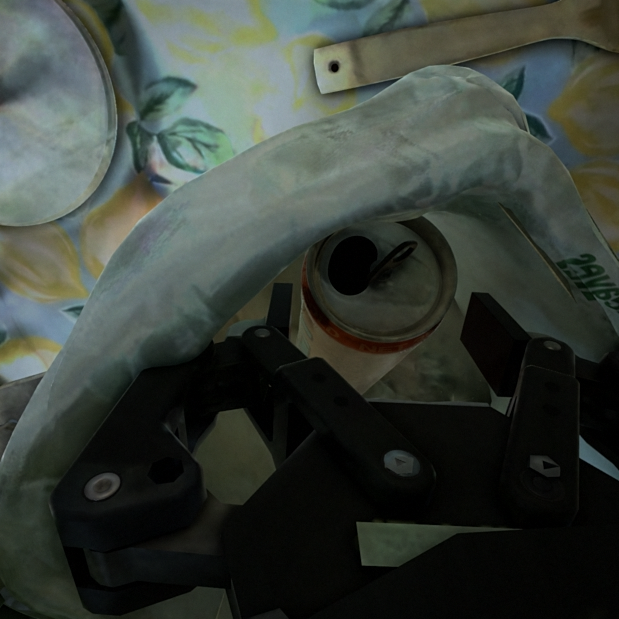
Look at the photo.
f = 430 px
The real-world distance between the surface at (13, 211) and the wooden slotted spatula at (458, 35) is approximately 31.3 centimeters.
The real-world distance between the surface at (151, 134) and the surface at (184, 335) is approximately 24.5 centimeters.
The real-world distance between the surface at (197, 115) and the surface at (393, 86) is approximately 21.0 centimeters.
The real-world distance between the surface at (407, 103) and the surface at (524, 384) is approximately 7.4 centimeters.
